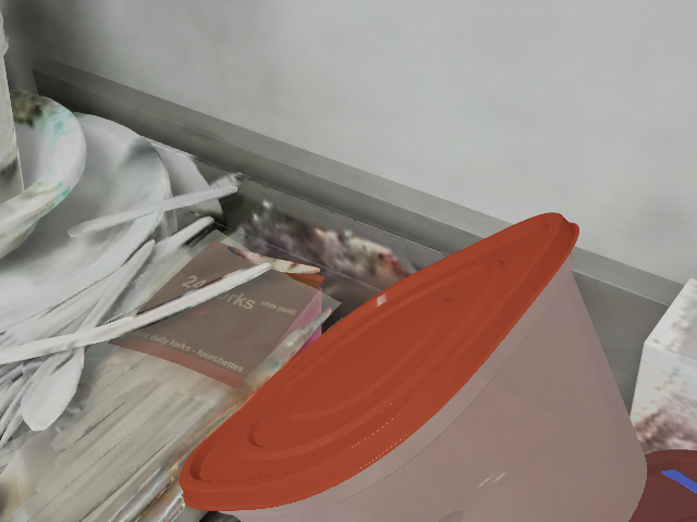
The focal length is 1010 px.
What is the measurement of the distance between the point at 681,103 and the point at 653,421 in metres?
0.135

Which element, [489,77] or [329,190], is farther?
[329,190]

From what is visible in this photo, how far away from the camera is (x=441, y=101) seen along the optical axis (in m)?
0.504

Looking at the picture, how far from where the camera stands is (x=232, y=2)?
555 millimetres

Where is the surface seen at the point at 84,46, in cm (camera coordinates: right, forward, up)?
(-17.3, 66.0, 14.1)

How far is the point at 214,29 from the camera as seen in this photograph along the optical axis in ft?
1.889

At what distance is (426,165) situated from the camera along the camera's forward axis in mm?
534

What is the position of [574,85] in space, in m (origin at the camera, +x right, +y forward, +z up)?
(0.100, 0.453, 0.078)

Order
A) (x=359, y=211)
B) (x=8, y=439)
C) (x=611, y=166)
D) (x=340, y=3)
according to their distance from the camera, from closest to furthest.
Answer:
(x=8, y=439) < (x=611, y=166) < (x=340, y=3) < (x=359, y=211)

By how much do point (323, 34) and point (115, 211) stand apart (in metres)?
0.164

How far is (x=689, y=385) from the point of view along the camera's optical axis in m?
0.414

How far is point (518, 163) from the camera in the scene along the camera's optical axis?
49.6 centimetres

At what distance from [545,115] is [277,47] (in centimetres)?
16.1

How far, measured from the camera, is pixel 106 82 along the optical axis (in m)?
0.659

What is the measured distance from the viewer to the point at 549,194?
0.495 metres

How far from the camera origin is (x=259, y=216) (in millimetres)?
601

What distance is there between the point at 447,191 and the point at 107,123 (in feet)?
0.776

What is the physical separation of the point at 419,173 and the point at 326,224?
0.064 metres

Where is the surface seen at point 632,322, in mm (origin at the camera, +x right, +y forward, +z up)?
(134, 482, -29)

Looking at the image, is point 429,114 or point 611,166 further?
point 429,114

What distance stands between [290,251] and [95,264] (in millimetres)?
123

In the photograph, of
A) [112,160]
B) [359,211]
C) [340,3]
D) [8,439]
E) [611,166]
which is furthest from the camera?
[112,160]
